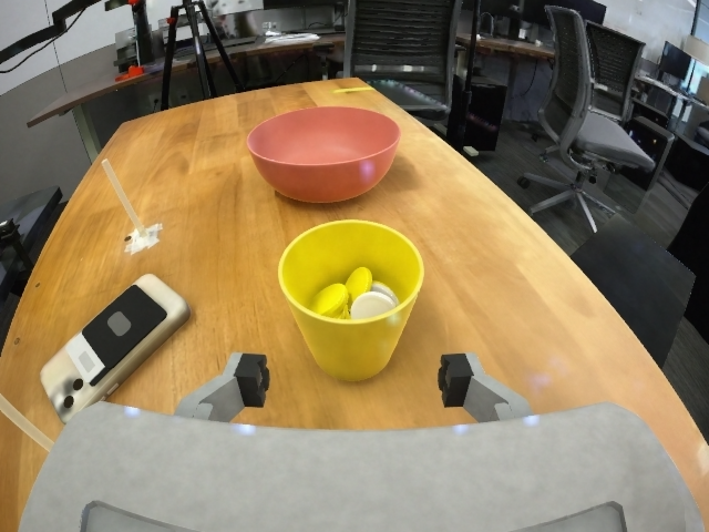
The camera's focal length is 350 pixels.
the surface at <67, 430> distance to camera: 7.7 centimetres
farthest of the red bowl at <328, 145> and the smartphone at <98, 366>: The red bowl
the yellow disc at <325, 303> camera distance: 20.9 centimetres
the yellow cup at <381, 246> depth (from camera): 21.2 centimetres
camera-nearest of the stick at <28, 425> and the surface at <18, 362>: The stick at <28, 425>
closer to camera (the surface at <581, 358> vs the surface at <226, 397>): The surface at <226, 397>
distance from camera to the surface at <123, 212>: 37.1 centimetres
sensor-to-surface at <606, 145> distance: 113.0 centimetres
